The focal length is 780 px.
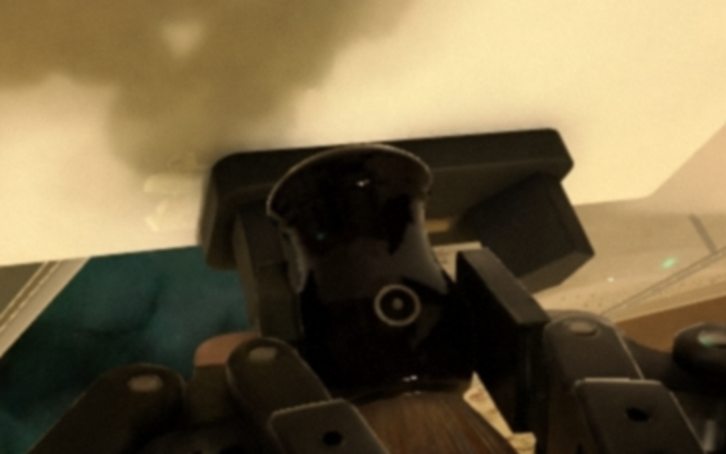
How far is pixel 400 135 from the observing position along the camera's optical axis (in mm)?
279

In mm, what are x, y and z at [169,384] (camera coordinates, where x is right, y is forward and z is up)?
(-29, 113, -23)

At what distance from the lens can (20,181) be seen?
0.24 meters

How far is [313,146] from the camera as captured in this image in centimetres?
26.9

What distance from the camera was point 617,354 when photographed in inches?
4.85

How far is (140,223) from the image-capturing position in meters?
0.28

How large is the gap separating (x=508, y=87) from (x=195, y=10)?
0.388 ft

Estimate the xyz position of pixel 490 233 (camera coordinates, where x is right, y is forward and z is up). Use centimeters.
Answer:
(4.6, 30.3, -0.2)

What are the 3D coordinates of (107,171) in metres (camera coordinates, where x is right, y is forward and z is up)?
(-0.085, 0.248, 0.019)

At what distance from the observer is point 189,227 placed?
0.29 m

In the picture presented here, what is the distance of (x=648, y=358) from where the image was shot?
0.438 ft

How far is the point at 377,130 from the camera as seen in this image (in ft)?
0.89

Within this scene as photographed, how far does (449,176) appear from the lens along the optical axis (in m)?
0.28
